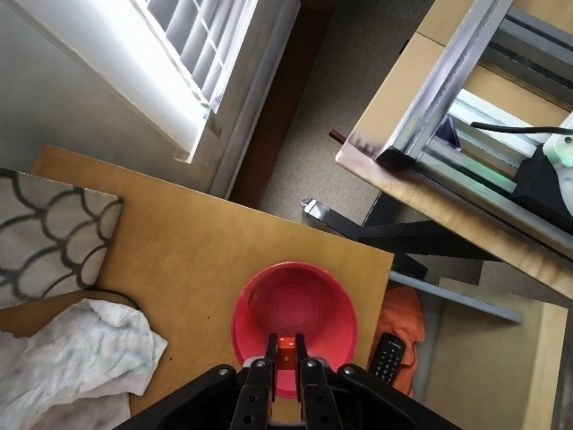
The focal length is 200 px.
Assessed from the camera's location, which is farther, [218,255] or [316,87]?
[316,87]

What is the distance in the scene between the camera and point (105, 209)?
0.754 feet

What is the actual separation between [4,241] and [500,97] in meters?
0.60

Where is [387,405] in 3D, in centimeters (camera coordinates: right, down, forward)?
(4.0, 7.6, 7.8)

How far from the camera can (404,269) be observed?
860 mm

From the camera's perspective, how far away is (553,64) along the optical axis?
0.26 metres

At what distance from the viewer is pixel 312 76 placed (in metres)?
1.08

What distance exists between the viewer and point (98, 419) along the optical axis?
0.22 meters

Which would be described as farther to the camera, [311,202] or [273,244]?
[311,202]

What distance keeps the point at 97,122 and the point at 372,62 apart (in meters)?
1.29

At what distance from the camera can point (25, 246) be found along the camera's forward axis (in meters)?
0.17

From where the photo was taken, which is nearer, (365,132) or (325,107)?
(365,132)

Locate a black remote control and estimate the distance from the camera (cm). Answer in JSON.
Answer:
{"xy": [392, 344], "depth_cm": 40.3}

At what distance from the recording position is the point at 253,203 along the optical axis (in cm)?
101.2

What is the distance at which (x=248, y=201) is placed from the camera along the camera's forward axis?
3.328ft

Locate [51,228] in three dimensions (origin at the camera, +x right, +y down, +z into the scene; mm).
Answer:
(-220, 13, 183)

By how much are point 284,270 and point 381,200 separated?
80.8 centimetres

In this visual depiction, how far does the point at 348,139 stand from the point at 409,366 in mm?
473
